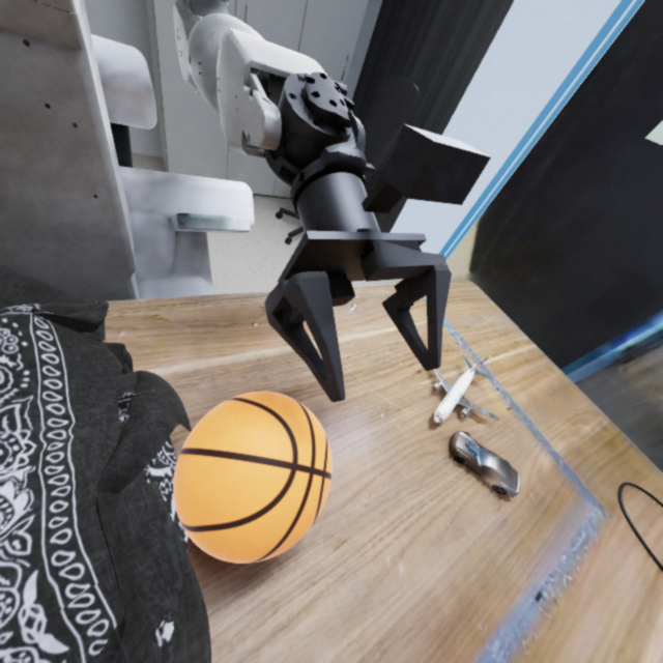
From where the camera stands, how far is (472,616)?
9.71 inches

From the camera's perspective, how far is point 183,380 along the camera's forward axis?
297 mm

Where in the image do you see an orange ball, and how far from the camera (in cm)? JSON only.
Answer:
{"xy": [244, 456], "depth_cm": 16.6}

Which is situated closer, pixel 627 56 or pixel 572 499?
pixel 572 499

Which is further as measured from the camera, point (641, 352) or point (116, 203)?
point (641, 352)

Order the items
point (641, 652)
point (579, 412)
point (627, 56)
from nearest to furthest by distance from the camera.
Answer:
point (641, 652)
point (579, 412)
point (627, 56)

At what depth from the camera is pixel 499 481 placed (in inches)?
12.86

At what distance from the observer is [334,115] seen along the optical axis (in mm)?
202

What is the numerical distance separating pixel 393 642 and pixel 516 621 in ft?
0.431

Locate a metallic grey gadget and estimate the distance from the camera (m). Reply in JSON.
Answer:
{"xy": [501, 471], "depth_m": 0.328}

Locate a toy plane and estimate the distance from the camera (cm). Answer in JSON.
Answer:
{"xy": [443, 408], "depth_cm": 36.2}

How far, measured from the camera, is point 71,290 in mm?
416

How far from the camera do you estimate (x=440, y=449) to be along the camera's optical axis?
34.9cm

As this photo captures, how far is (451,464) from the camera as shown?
33.9 cm

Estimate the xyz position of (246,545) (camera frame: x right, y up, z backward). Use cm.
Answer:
(-5.0, -12.6, -16.0)

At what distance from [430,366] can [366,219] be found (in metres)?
0.124

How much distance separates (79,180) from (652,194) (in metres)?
1.874

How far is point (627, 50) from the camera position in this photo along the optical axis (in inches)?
44.92

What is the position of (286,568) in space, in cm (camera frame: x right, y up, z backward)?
(-3.7, -19.6, -22.6)
